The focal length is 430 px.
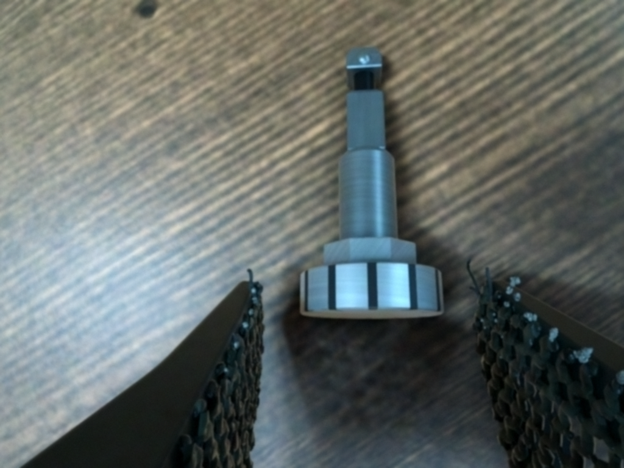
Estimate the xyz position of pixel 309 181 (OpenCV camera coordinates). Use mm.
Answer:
(-1, -13, 104)

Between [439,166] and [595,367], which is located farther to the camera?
[439,166]

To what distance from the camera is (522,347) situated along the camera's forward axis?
7.1 centimetres

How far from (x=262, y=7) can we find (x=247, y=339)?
8.3 cm

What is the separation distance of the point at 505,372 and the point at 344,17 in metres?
0.087

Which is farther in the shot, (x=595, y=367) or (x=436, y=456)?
(x=436, y=456)

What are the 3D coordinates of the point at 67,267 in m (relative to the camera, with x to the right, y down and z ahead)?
(-0.062, 0.009, 0.109)

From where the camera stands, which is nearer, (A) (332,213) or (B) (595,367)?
(B) (595,367)

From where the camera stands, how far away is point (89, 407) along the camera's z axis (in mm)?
106

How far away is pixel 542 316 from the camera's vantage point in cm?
6.9

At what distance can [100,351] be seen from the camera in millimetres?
107

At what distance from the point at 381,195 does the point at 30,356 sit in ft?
0.316

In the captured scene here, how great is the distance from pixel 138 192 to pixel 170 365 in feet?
0.215

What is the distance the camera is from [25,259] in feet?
0.361

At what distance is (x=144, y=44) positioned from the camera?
11.0 cm

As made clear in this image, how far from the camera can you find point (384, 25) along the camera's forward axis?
0.104m

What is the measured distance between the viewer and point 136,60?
110mm

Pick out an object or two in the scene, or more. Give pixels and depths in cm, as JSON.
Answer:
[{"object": "wheel shaft", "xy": [348, 289], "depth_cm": 7.3}]
